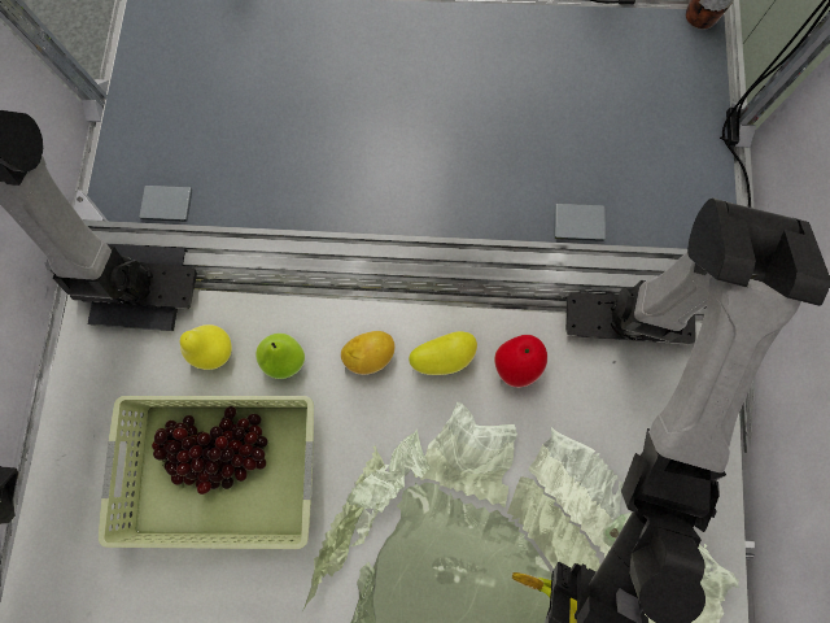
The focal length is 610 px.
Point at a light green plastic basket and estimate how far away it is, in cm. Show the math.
Pixel: (267, 497)
Edges: (105, 472), (312, 472)
Apparent span = 312 − 105 = 207 px
Real span ≈ 29.8 cm
Distance from the camera = focal length × real span ÷ apparent span = 610 × 29.8 ÷ 207 = 87.8 cm
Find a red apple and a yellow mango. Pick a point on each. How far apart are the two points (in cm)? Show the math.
Red apple: pixel (524, 367), depth ≈ 89.8 cm
Yellow mango: pixel (453, 349), depth ≈ 91.6 cm
Difference across the image ≈ 10.7 cm
Depth difference = 91.6 − 89.8 = 1.8 cm
Total distance = √(difference across the image² + depth difference²) = √(10.7² + 1.8²) = 10.9 cm
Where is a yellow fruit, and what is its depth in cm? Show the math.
Pixel: (196, 351)
Edges: (183, 355), (230, 339)
Apparent span = √((230 − 183)² + (355 − 339)²) = 50 px
Real span ≈ 7.4 cm
Distance from the camera = focal length × real span ÷ apparent span = 610 × 7.4 ÷ 50 = 90.3 cm
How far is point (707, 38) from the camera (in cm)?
112.0
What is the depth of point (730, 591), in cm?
88.1
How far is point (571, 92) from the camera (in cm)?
110.2
